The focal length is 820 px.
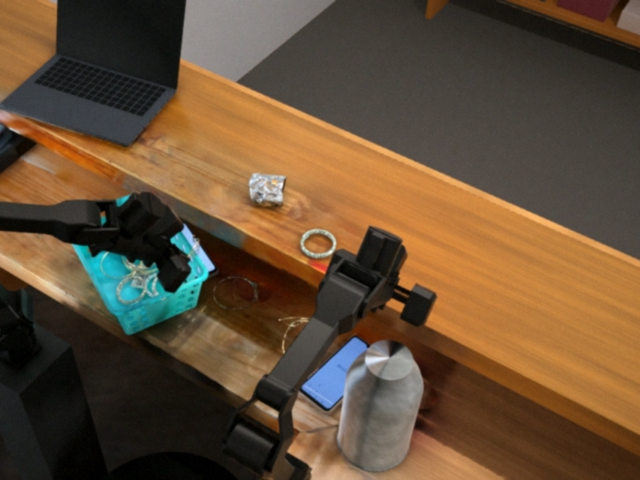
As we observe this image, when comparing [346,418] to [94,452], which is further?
[94,452]

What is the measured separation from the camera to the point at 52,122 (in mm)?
1762

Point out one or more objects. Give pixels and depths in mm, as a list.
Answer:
- flat black box [9,149]: 1973 mm
- silver metal bottle [365,438]: 1416 mm
- silver crinkled cuff [271,187]: 1607 mm
- dark open laptop computer [107,55]: 1879 mm

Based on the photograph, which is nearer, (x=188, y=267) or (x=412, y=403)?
(x=412, y=403)

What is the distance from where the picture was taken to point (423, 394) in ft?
5.16

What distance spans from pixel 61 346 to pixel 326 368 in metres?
0.54

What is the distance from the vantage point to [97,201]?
4.715 feet

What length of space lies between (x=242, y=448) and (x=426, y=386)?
0.58 m

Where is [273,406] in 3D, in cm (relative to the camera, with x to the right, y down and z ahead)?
(-6.2, 22.3, 108.8)

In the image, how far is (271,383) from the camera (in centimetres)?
109.0

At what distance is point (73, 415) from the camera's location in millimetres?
1779

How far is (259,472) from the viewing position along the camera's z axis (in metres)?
1.09

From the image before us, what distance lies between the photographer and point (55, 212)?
1.38m

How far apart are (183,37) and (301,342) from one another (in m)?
2.45

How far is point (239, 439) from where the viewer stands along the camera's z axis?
1097 millimetres

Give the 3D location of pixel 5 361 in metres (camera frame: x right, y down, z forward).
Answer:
(-0.620, 0.241, 1.612)

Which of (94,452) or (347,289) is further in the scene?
(94,452)

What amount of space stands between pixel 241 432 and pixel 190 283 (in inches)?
22.38
